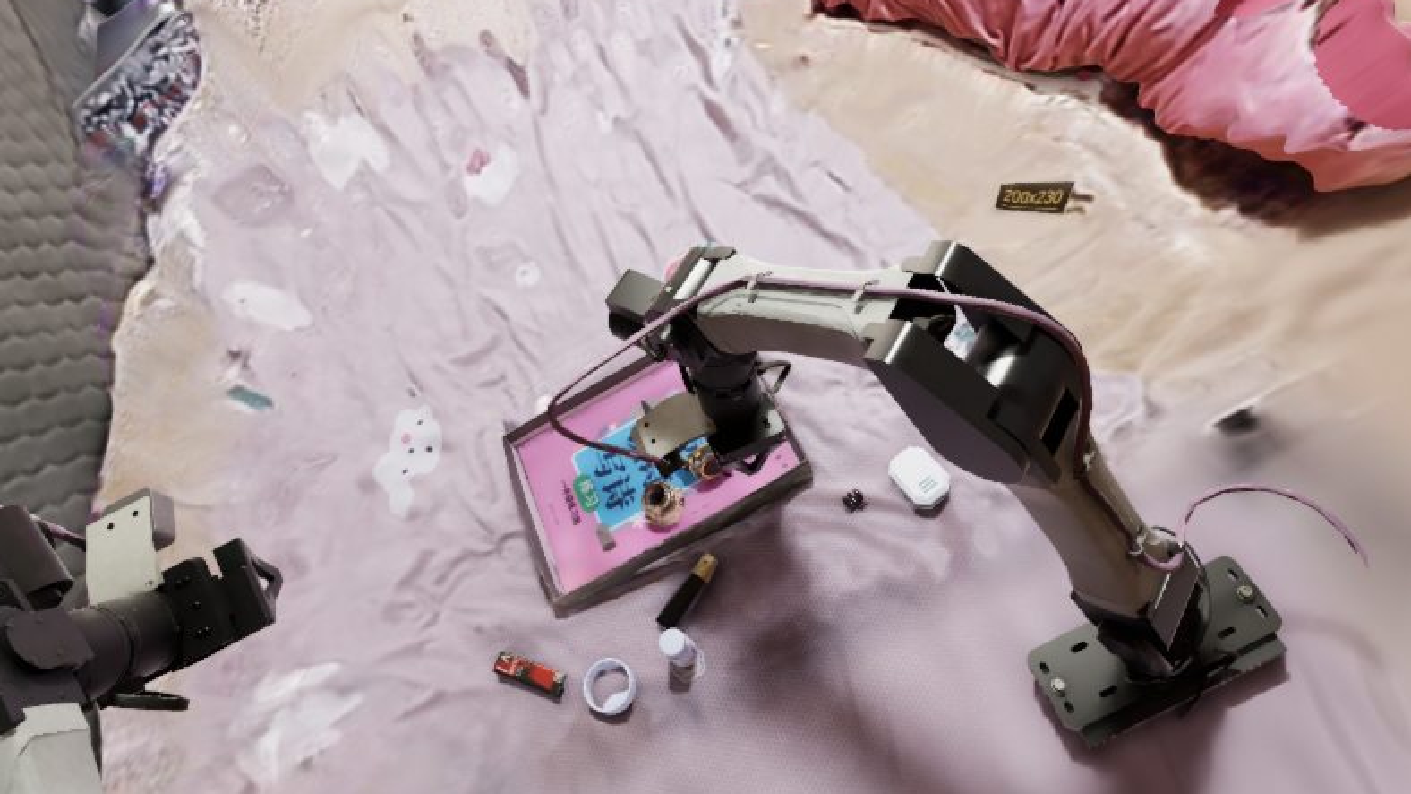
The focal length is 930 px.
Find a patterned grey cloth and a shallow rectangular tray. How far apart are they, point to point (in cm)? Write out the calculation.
Patterned grey cloth: pixel (133, 83), depth ~ 177.0 cm
Shallow rectangular tray: pixel (761, 497), depth ~ 97.8 cm
Offset in the image plane ~ 130.2 cm
Depth offset = 177.0 - 97.8 = 79.2 cm
Distance = sqrt(offset in the image plane**2 + depth offset**2) = sqrt(130.2**2 + 79.2**2) = 152.4 cm
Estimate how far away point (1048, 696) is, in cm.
78.9
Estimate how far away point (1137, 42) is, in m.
1.05
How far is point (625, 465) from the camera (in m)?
1.07
